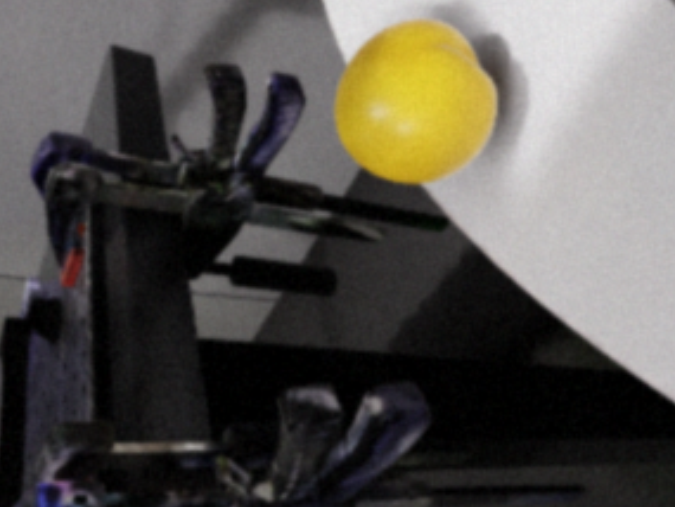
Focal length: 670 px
### What's the distance from my viewpoint to the orange yellow fruit at pixel (434, 86) in centimeters? Answer in a sentence.
It's 22.0 cm away.

### Say which is nearer to the lens: point (5, 283) or point (616, 3). Answer in a sentence.
That's point (616, 3).

### Estimate how far from the lens point (268, 302) is. [centimeters] Answer in a sentence.
It's about 201.9 cm away.

### Going by depth from the camera, is point (5, 174) the nearer one relative to point (474, 122)? Reply YES or NO.
NO.

### Give me the depth of point (612, 332). [centimeters] Answer in a sentence.
The camera is 19.5 cm from point (612, 332).

### Is point (425, 88) out past 9.1 cm from the camera? Reply YES or NO.
YES.

### Straight-line distance, the orange yellow fruit at pixel (434, 86) to point (5, 283) in centimeters? Tell me briefly.
Around 168.3 cm.

